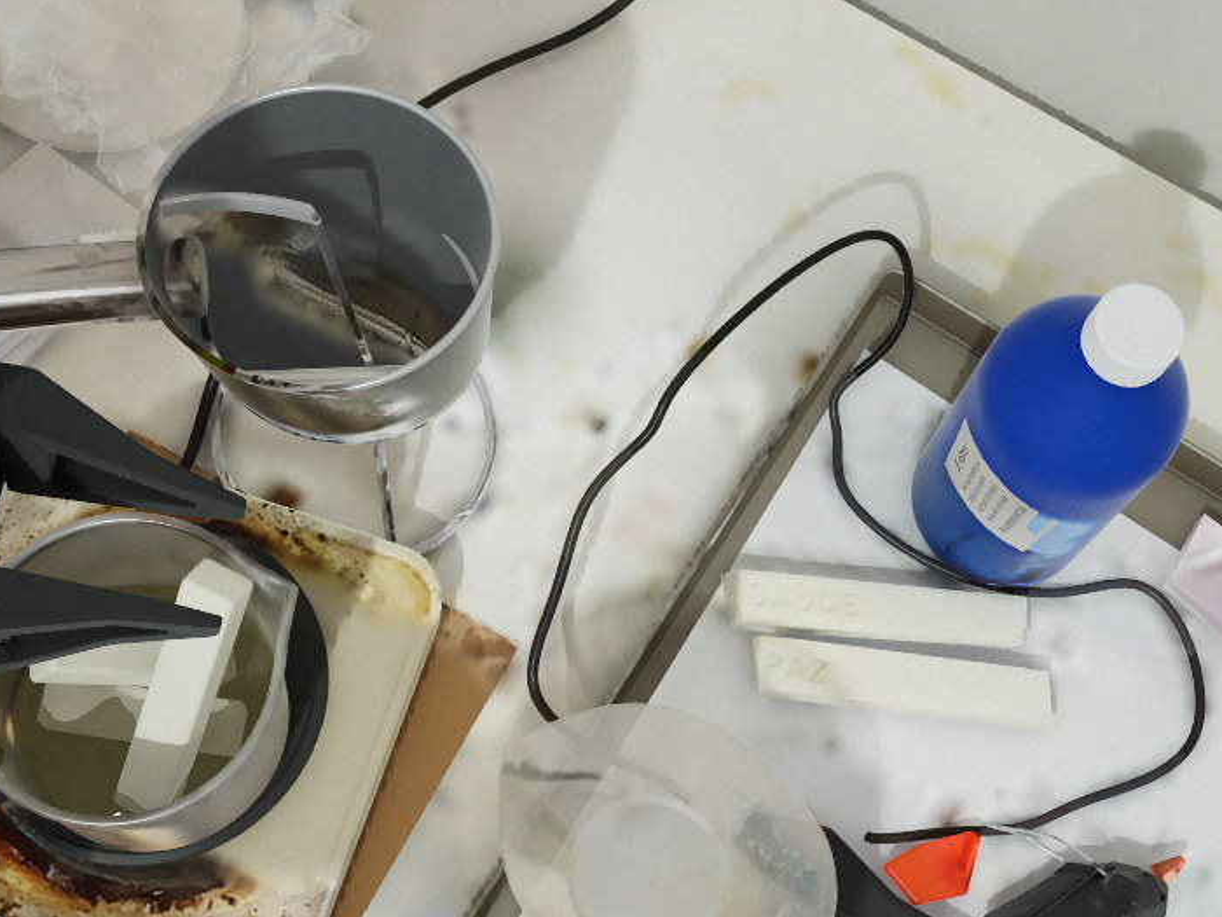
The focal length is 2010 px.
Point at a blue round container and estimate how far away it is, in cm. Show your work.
Position in the image: (1018, 495)
Edges: (965, 383), (1122, 508)
Span in the image = sqrt((1122 - 965)**2 + (508 - 383)**2) = 201 px
Physical span ~ 8.8 cm
Depth = focal length * physical span / span in the image = 2010 * 8.8 / 201 = 88.0 cm
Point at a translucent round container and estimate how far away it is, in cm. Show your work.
Position in the image: (622, 778)
Edges: (499, 780), (835, 905)
Span in the image = sqrt((835 - 499)**2 + (905 - 780)**2) = 358 px
Physical span ~ 14.9 cm
Depth = focal length * physical span / span in the image = 2010 * 14.9 / 358 = 83.7 cm
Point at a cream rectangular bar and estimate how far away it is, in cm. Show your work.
Position in the image: (882, 675)
Edges: (754, 664), (1050, 701)
Span in the image = sqrt((1050 - 754)**2 + (701 - 664)**2) = 298 px
Physical span ~ 14.4 cm
Depth = focal length * physical span / span in the image = 2010 * 14.4 / 298 = 97.1 cm
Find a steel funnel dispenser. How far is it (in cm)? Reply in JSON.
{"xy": [304, 194], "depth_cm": 84.2}
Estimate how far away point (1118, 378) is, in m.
0.811
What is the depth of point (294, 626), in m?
0.902
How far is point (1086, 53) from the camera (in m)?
1.078
